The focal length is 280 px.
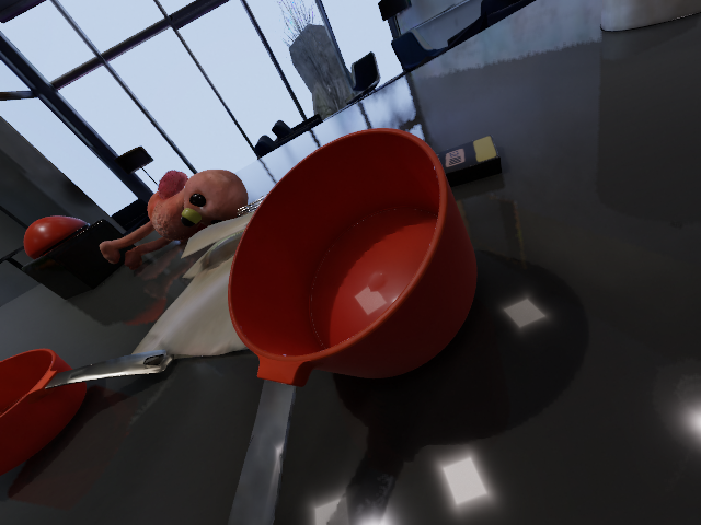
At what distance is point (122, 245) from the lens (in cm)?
40.7

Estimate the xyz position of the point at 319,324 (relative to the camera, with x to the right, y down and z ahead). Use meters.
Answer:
(-0.015, 0.030, 0.136)

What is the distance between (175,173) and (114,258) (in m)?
0.148

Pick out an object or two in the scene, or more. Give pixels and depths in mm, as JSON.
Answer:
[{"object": "large measuring cup", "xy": [358, 232], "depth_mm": 149}, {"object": "red measuring cup", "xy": [29, 375], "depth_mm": 210}, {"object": "pink flamingo plush", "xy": [222, 199], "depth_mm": 355}]

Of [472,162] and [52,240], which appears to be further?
[52,240]

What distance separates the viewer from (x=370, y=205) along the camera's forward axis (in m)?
0.144

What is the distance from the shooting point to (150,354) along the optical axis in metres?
0.185

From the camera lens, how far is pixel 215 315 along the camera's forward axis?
0.192 metres

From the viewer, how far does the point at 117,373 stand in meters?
0.174

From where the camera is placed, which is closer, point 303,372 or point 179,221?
point 303,372

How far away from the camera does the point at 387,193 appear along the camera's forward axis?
0.440 ft

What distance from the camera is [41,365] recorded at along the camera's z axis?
210 mm

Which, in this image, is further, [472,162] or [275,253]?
[472,162]

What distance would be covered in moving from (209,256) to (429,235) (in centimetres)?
25.2

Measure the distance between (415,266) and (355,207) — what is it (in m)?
0.046

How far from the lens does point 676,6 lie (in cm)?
23.2

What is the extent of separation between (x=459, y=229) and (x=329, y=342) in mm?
77

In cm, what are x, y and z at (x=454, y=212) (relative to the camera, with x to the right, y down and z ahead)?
(2.8, -1.4, 7.8)
